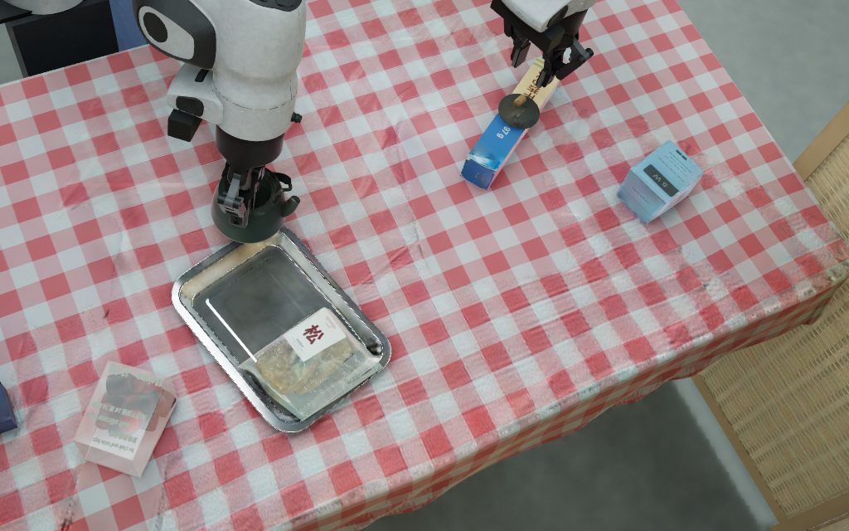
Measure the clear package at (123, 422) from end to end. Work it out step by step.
Real span ~ 12.1 cm
Endpoints: (104, 466), (147, 370)
Span in the image = sqrt((147 - 104)**2 + (466 - 370)**2) = 105 px
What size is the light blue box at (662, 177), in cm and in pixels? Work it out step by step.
Real span ~ 10.7 cm
Endpoints: (631, 210), (686, 154)
Span in the image = sqrt((686 - 631)**2 + (210 - 154)**2) = 78 px
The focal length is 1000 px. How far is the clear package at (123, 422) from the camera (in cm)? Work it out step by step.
Depth = focal length * real span / span in the image = 1000 * 12.1 / 105 = 115.2 cm
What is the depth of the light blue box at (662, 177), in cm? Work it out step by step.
Depth = focal length * real span / span in the image = 1000 * 10.7 / 78 = 137.2 cm
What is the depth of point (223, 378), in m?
1.223
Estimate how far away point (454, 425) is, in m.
1.241
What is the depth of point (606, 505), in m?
1.970
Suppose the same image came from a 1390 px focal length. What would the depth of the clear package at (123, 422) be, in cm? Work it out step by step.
Depth = focal length * real span / span in the image = 1390 * 12.1 / 105 = 160.2 cm
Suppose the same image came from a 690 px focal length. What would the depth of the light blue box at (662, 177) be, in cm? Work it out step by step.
Depth = focal length * real span / span in the image = 690 * 10.7 / 78 = 94.7 cm
